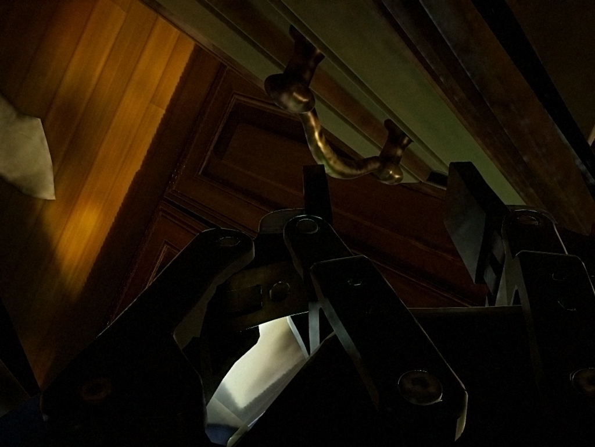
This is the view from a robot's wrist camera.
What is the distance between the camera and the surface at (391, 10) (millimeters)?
Maybe 118 millimeters.
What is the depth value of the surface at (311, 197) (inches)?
Roughly 5.6 inches from the viewpoint.
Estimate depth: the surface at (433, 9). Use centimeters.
11.3 centimeters or so.
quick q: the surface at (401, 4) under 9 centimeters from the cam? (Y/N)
N
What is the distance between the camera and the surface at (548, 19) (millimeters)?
Approximately 333 millimeters.
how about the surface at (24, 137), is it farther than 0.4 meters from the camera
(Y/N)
Y
